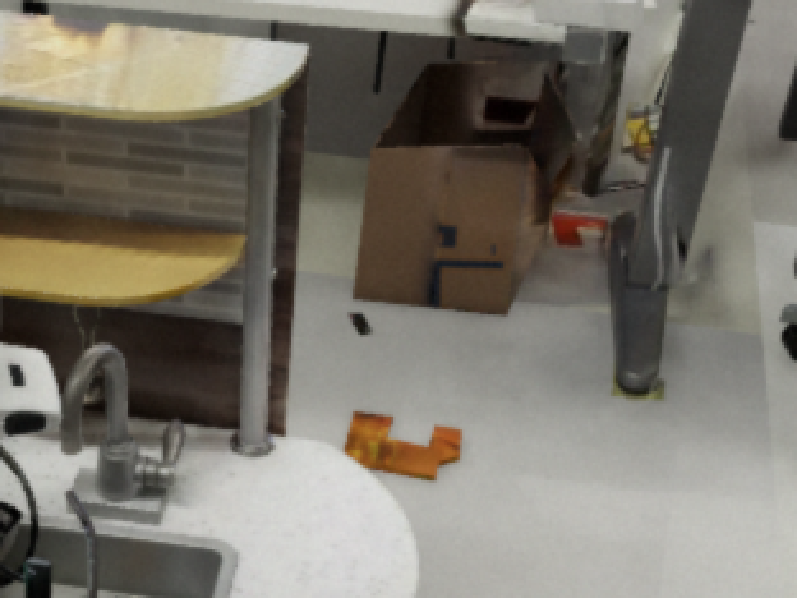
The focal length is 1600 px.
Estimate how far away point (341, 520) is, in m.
1.54
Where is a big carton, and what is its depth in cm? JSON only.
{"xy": [481, 162], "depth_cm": 263.5}
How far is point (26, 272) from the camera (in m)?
1.39
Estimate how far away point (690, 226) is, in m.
2.78
